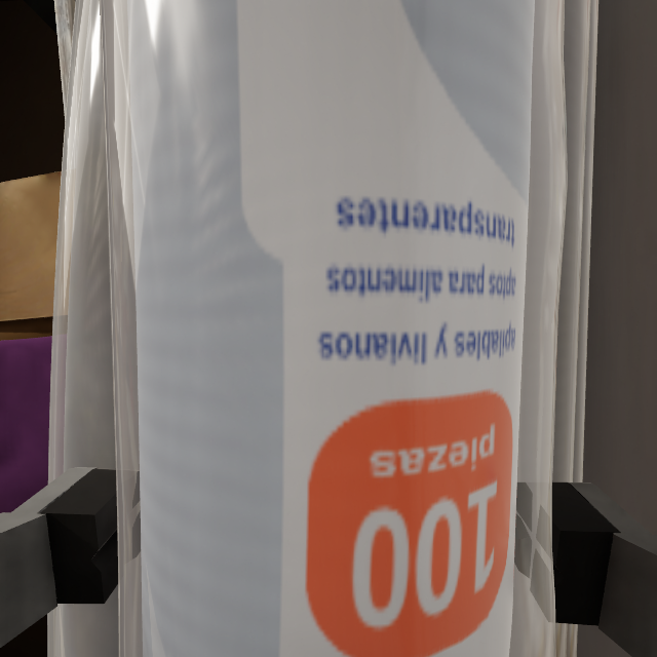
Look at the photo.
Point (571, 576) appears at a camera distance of 6.4 centimeters.
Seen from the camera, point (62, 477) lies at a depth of 7.5 centimeters.
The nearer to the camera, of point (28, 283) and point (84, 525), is point (84, 525).
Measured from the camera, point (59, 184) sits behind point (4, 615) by 22.9 centimeters.
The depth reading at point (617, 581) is 6.2 centimeters.
